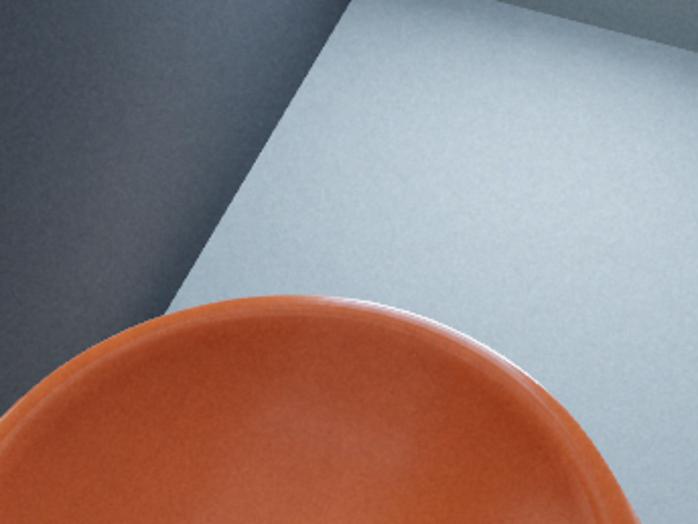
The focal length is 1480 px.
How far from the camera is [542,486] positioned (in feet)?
0.336

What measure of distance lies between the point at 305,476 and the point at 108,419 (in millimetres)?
15

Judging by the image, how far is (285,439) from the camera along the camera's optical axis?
0.344 feet

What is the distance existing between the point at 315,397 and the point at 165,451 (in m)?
0.011

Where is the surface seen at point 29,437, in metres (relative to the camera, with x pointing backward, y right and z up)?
(-0.104, -0.022, -0.012)

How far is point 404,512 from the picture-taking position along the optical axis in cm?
10.1

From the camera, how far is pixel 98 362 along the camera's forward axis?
108 mm

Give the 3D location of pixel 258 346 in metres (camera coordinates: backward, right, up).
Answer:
(-0.110, -0.007, -0.006)

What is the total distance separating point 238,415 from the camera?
0.106 meters

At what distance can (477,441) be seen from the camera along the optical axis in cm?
10.5

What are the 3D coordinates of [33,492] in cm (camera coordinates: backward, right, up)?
(-10.2, -2.2, -1.6)

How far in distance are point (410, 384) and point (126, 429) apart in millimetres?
21

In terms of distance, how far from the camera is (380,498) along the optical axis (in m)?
0.102

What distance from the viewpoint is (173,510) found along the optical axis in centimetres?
10.1

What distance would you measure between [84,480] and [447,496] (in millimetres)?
25

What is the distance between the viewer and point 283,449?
104 millimetres
